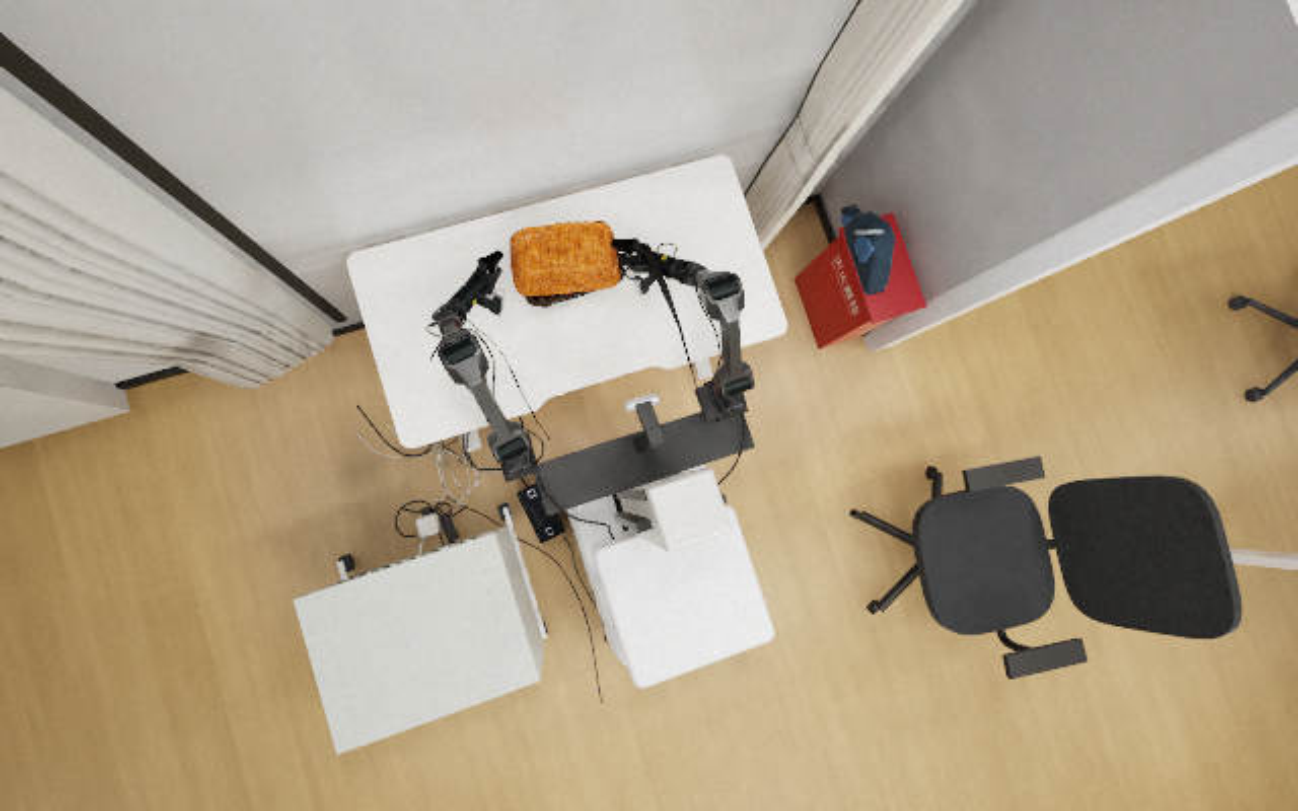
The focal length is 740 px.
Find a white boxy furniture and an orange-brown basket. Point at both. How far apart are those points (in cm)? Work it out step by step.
White boxy furniture: pixel (469, 609), depth ≈ 218.5 cm
Orange-brown basket: pixel (530, 272), depth ≈ 200.3 cm
Gap across the image ≈ 98.0 cm
Depth gap = 218.5 − 200.3 = 18.2 cm
Distance = √(gap across the image² + depth gap²) = √(98.0² + 18.2²) = 99.7 cm
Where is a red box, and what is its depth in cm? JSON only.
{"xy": [836, 305], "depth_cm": 276.4}
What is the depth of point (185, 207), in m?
1.664
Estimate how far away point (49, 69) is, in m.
1.151
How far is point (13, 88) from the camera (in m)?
1.163
